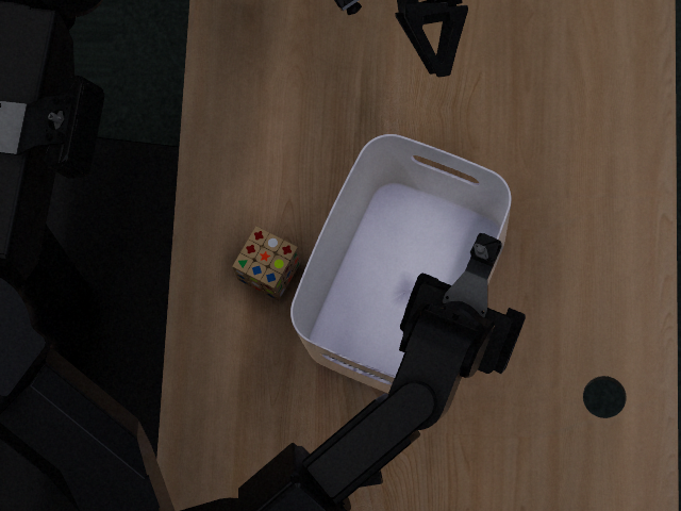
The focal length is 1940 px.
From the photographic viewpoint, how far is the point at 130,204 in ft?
9.173

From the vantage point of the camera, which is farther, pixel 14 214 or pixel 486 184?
pixel 486 184

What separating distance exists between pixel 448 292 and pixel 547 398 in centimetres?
28.8

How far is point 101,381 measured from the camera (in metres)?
2.722

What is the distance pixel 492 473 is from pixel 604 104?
47.0 centimetres

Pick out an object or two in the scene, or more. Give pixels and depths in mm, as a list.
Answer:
- wooden puzzle cube (266, 254): 2252 mm

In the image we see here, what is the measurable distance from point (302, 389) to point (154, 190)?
63.5 centimetres

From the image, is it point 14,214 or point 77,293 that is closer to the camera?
point 14,214

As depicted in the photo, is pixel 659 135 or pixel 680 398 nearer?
pixel 659 135

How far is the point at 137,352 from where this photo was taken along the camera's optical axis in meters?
2.731

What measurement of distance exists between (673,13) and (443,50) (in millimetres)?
361

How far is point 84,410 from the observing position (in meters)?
1.901

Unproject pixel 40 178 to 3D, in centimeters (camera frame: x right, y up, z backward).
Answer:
(-30.0, 7.7, -194.3)

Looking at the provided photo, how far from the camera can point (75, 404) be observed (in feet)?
6.226

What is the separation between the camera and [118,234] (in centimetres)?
278.4

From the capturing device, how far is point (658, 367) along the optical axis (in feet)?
7.351

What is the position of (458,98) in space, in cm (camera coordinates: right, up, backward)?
(14.3, 19.0, -235.4)

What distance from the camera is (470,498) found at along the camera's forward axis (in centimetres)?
221.1
